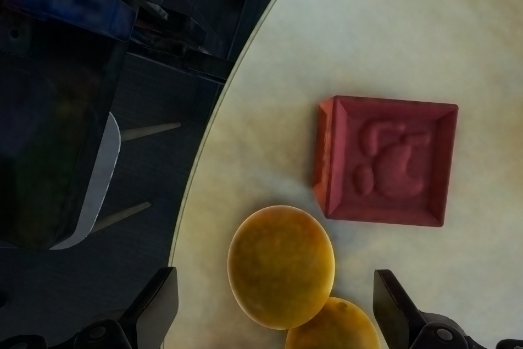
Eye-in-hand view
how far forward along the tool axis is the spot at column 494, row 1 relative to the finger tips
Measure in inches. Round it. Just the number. 2
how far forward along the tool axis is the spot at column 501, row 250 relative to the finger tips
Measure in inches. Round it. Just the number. 2
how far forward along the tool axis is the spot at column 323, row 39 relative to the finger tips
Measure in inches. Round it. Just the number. 2
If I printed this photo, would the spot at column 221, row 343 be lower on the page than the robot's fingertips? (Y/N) Y
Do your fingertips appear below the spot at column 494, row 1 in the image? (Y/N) Y
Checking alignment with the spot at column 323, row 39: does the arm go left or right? right
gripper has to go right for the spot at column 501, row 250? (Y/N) Y
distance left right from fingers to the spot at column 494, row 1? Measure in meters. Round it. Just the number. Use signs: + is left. -0.13
